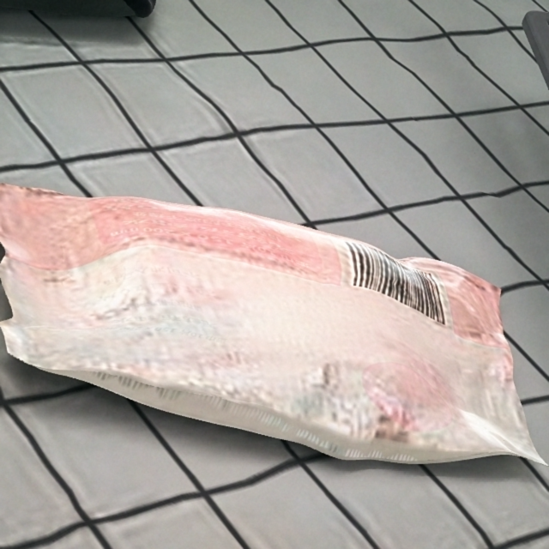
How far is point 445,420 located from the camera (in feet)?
1.786

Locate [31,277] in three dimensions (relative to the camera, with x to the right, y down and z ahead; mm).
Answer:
(-71, 1, 531)

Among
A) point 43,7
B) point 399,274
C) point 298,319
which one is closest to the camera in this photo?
point 298,319

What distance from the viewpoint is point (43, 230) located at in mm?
552

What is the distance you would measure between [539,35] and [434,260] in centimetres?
13.7

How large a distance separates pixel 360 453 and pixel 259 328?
4.7 centimetres

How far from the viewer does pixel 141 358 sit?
0.506 m

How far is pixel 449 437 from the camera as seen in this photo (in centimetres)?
54.0

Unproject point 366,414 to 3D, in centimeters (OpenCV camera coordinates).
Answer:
(2.7, 4.1, 52.8)

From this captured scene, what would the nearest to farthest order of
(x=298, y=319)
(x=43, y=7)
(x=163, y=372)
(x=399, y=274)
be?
(x=163, y=372) < (x=298, y=319) < (x=399, y=274) < (x=43, y=7)

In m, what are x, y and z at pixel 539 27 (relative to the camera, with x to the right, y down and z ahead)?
(0.104, -0.097, 0.710)

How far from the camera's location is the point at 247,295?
21.25 inches

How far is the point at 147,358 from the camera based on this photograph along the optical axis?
0.506 metres

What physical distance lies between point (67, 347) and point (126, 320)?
0.077 ft

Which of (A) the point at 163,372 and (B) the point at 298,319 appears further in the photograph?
(B) the point at 298,319

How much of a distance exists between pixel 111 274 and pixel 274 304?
4.9cm

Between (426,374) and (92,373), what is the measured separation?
11.2 cm

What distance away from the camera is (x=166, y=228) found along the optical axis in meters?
0.551

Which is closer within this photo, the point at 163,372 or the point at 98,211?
the point at 163,372

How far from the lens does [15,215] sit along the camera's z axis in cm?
55.4

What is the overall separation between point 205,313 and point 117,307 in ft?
0.084

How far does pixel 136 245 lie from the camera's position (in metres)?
0.542

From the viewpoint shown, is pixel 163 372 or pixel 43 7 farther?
pixel 43 7
